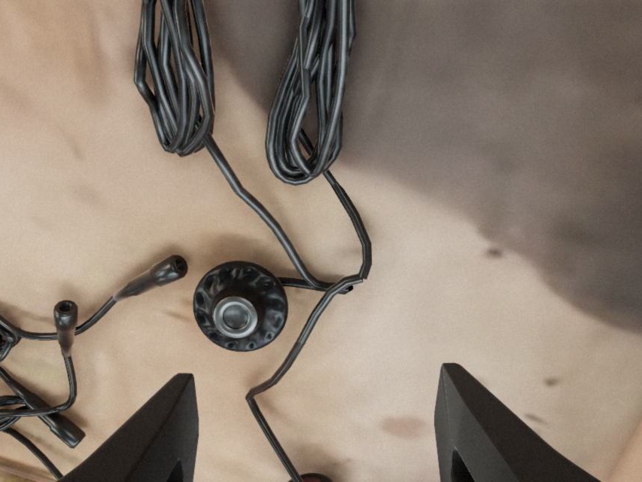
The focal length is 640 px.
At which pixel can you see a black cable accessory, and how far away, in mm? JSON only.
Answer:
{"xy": [66, 311], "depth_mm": 309}

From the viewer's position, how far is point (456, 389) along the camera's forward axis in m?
0.100

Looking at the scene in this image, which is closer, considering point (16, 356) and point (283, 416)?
point (283, 416)

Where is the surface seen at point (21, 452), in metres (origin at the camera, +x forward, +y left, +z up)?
(0.398, 0.185, -0.130)

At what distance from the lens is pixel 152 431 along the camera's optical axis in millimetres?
89

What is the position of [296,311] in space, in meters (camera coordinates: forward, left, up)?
(0.288, 0.011, -0.032)

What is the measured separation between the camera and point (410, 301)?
0.271m

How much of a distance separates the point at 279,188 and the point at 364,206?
1.38 inches

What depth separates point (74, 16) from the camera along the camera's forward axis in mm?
242

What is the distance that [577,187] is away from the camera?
0.229 m

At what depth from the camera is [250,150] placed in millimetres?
253

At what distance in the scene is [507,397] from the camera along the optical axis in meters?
0.284

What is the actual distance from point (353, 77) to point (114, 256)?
143mm

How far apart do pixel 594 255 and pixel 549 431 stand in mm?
93

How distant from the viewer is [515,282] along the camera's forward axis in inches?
9.99

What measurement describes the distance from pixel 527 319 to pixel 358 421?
0.101 meters

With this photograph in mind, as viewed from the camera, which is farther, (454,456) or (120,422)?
(120,422)

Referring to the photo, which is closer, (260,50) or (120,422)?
(260,50)
